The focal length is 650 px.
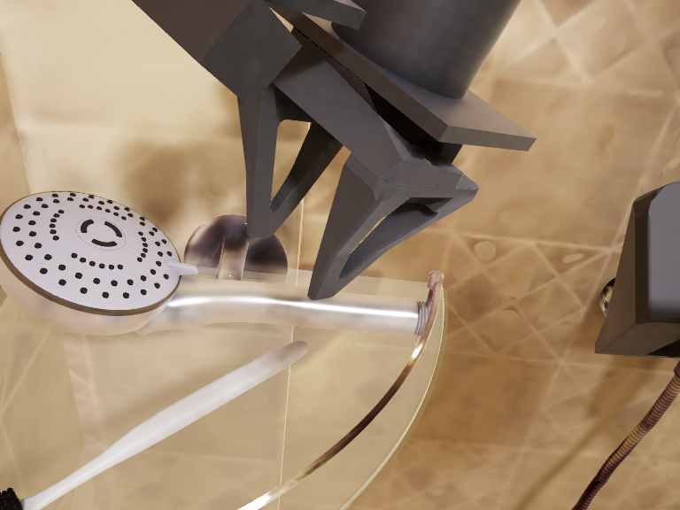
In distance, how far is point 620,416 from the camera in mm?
738

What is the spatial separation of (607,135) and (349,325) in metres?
0.303

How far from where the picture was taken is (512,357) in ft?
2.252

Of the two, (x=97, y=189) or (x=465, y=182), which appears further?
(x=97, y=189)

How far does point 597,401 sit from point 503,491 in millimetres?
193

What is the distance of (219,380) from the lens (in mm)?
329

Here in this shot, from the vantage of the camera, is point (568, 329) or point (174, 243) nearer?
point (174, 243)

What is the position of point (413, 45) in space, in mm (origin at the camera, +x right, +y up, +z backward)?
(24, 69, -214)

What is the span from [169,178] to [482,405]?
1.594 feet

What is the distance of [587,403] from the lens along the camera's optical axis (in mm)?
726

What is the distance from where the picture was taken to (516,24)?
479 mm

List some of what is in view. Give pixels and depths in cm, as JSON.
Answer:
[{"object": "metal shower hose", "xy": [638, 436], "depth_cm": 69.0}, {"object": "white toothbrush", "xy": [250, 378], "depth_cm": 33.3}]

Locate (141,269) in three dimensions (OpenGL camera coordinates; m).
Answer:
(-0.104, -0.008, -0.337)

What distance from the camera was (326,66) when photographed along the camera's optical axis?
228mm

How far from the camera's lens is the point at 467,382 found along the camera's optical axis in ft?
2.332

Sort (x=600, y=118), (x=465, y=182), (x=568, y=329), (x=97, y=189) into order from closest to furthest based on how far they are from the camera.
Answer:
(x=465, y=182)
(x=97, y=189)
(x=600, y=118)
(x=568, y=329)

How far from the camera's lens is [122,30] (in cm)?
33.7

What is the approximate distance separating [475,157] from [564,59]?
0.334ft
